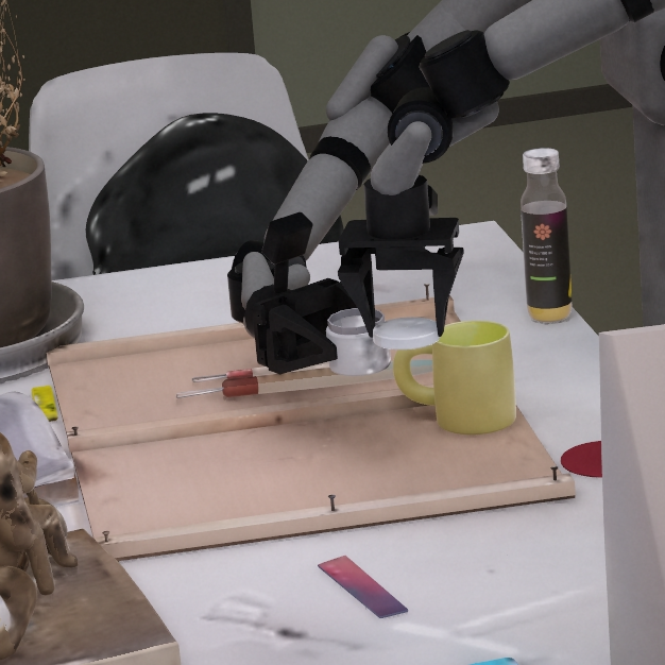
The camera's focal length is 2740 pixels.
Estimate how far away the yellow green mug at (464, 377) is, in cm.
285.5
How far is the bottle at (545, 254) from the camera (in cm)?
311.0
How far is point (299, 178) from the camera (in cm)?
291.8
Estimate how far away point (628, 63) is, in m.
2.778
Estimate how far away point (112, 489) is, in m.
2.675
